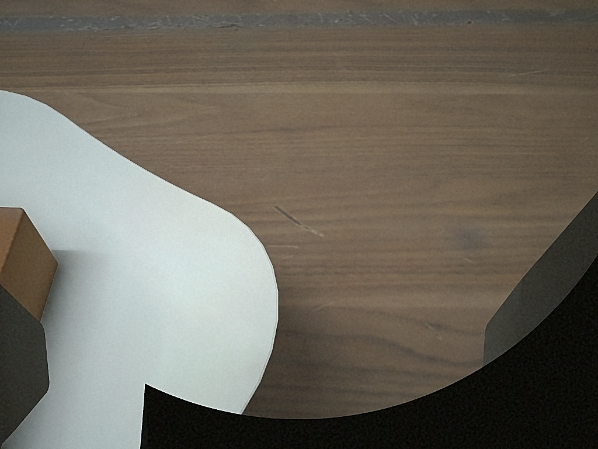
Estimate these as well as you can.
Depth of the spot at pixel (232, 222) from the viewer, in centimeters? 23.9 cm
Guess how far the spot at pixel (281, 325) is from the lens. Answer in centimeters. 34.1 cm
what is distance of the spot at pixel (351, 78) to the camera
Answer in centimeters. 45.5 cm
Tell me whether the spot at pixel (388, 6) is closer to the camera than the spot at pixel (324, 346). no
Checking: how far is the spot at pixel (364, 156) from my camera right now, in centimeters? 41.2 cm
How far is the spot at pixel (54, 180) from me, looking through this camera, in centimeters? 27.0 cm
